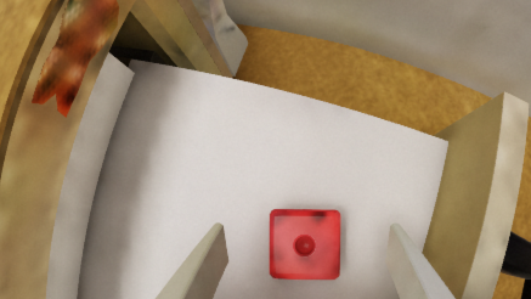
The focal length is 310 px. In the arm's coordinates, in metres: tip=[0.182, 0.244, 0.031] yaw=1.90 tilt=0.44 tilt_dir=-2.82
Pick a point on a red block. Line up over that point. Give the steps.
Red block: at (295, 252)
Where the gripper would land: (307, 235)
Offset right in the picture: about -0.006 m
Offset up in the picture: about -0.008 m
Picture right, in the arm's axes = (cos(yaw), sin(yaw)) = (cos(1.90), sin(1.90)) = (-0.323, 0.946)
Picture up, in the arm's axes = (-sin(yaw), cos(yaw)) = (-0.946, -0.323)
Move = offset right * picture right + offset up * picture up = -0.006 * (-0.323, 0.946) + (-0.008) * (-0.946, -0.323) = (0.010, -0.003) m
Target = tip + move = (0.182, 0.244) + (0.010, -0.003) = (0.192, 0.241) m
Distance to move = sqrt(0.010^2 + (-0.003)^2) = 0.010 m
Already lined up (within 0.02 m)? 0.010 < 0.02, so yes
